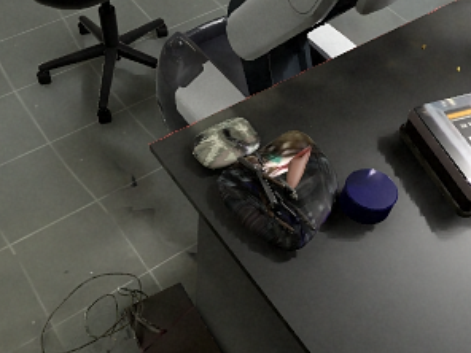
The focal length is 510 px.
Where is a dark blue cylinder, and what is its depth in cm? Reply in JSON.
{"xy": [368, 191], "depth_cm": 66.8}
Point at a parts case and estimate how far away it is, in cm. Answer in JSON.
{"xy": [447, 128], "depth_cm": 71.7}
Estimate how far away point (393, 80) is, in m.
0.846
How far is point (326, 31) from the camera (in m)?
1.621
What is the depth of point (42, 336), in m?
1.380
